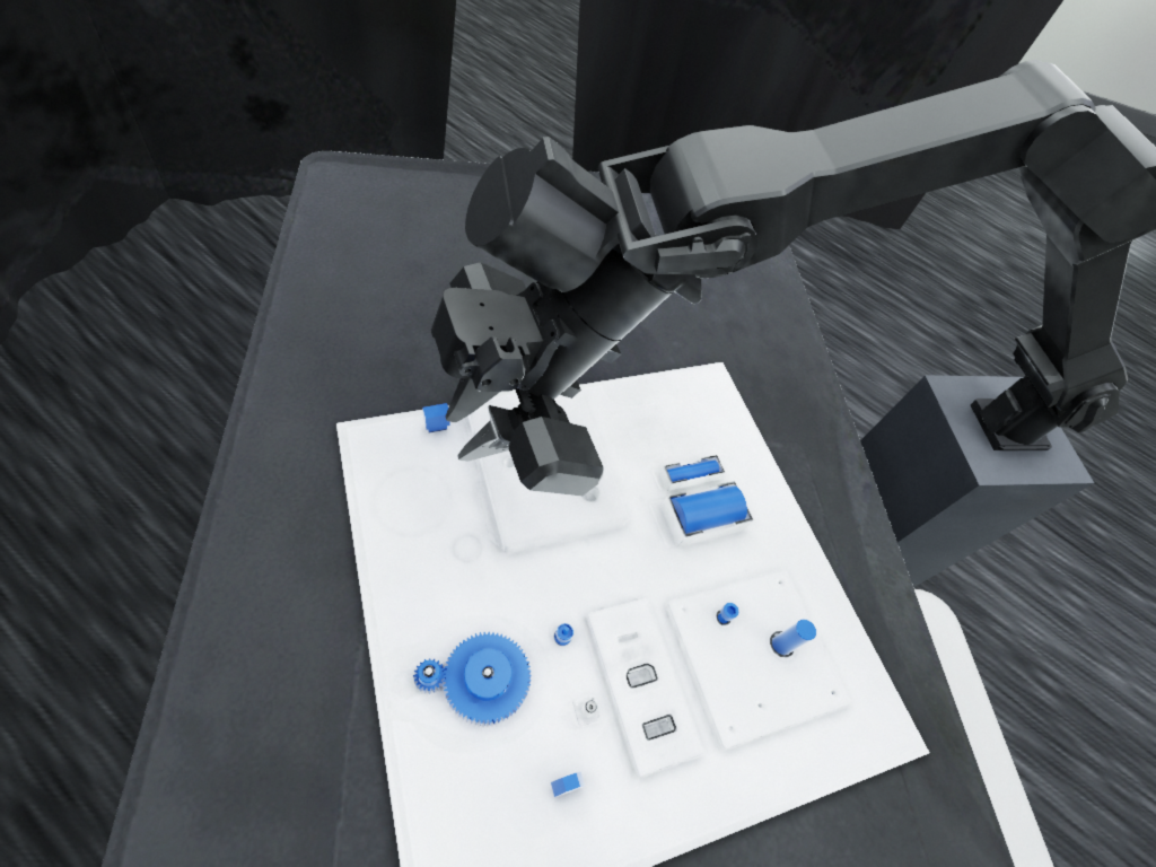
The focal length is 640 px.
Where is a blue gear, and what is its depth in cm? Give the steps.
Location: (467, 657)
Endpoints: (443, 667), (529, 689)
Apparent size = sqrt((529 - 443)^2 + (689 - 667)^2) = 89 px
Physical size ≈ 6.2 cm
Distance from the camera = focal length * physical size / apparent size = 640 * 6.2 / 89 = 44.6 cm
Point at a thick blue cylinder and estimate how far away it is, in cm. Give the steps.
Location: (703, 514)
Endpoints: (678, 516), (745, 501)
Apparent size = sqrt((745 - 678)^2 + (516 - 501)^2) = 69 px
Physical size ≈ 6.0 cm
Distance from the camera = focal length * physical size / apparent size = 640 * 6.0 / 69 = 55.7 cm
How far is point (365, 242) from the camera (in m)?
0.69
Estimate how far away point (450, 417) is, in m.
0.50
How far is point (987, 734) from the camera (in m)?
1.04
